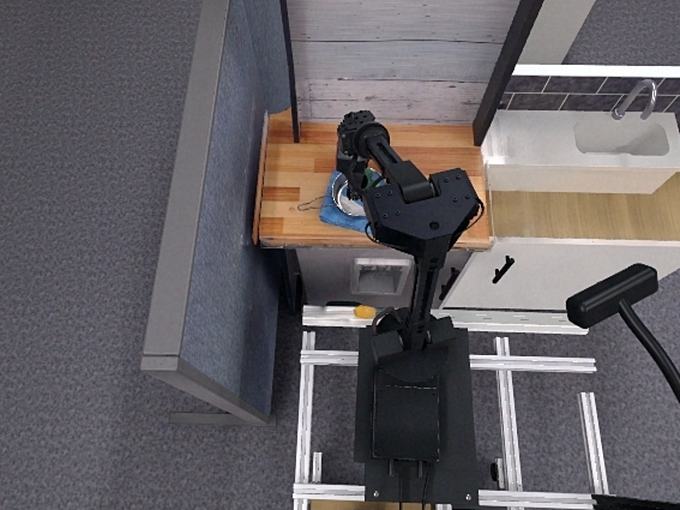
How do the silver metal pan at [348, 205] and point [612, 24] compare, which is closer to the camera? The silver metal pan at [348, 205] is closest.
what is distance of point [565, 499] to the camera Somewhere near 29.9 inches.
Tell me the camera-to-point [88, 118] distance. The depth is 68.0 inches.
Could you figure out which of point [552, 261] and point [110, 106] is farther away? It would be point [110, 106].
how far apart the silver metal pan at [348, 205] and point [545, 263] Straight line: 19.0 inches.
